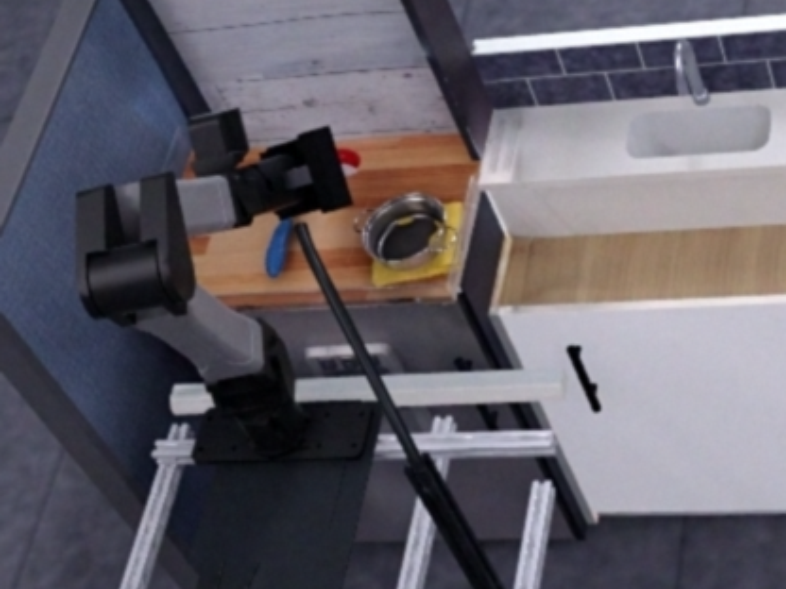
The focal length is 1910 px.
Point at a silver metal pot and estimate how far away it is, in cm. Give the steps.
Pixel: (382, 229)
Opposite edges: (368, 252), (443, 211)
Apparent span = sqrt((443 - 368)^2 + (252 - 211)^2) = 85 px
Real span ≈ 9.8 cm
Depth = focal length * real span / apparent span = 1910 * 9.8 / 85 = 220.2 cm
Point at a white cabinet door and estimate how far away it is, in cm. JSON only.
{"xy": [669, 418], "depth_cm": 239.3}
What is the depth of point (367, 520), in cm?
261.9
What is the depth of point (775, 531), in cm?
255.0
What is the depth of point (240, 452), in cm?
206.2
